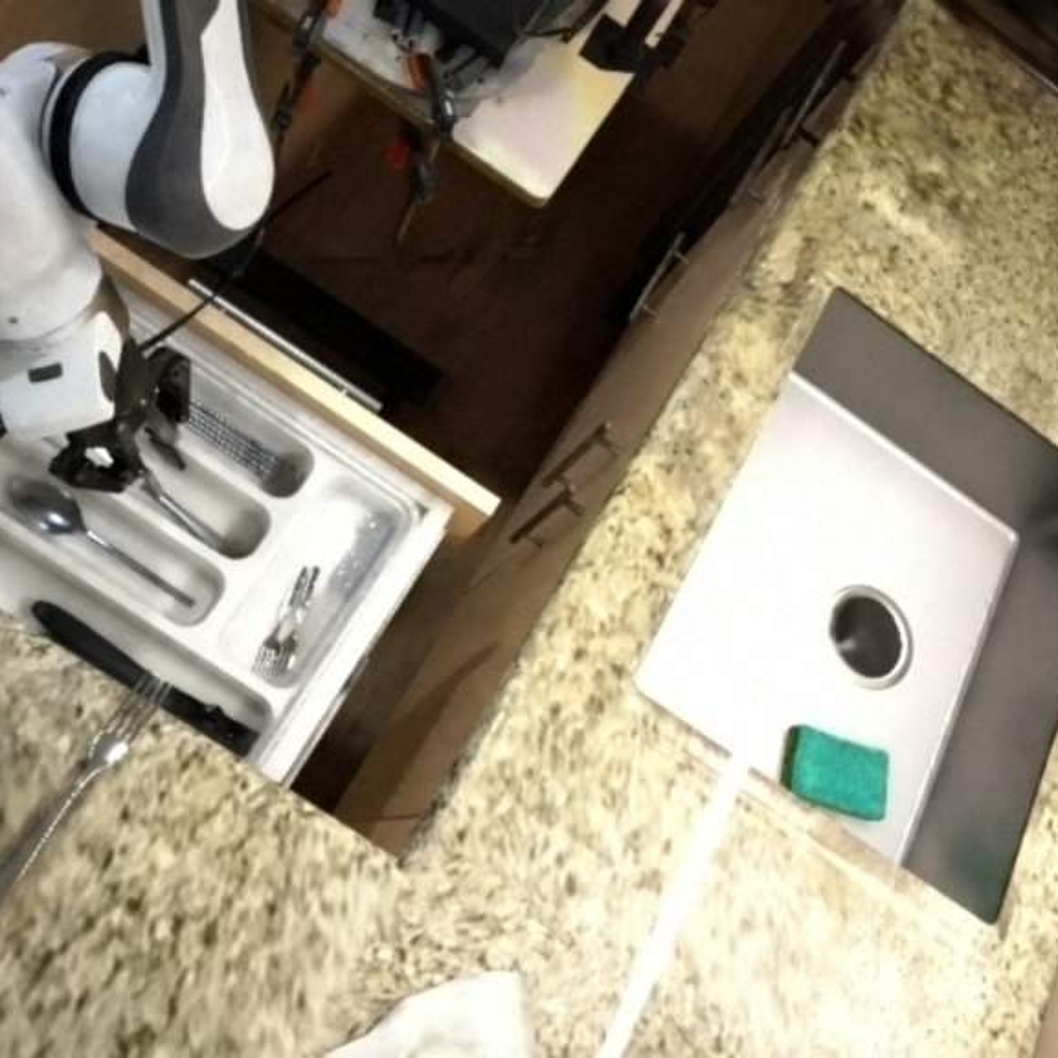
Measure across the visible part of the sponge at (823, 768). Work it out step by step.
Physical size: about 11.1 cm
Edge pixels: (784, 756), (887, 789)
Size in pixels = sqrt((887 - 784)^2 + (789 - 756)^2) = 108 px
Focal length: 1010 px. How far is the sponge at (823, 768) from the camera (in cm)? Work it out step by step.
Depth = focal length * physical size / size in pixels = 1010 * 11.1 / 108 = 103.8 cm
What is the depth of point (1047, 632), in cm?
102.9
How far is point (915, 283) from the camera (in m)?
1.04
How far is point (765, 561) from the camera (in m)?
1.07
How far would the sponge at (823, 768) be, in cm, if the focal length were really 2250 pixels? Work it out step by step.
Depth = focal length * physical size / size in pixels = 2250 * 11.1 / 108 = 231.2 cm
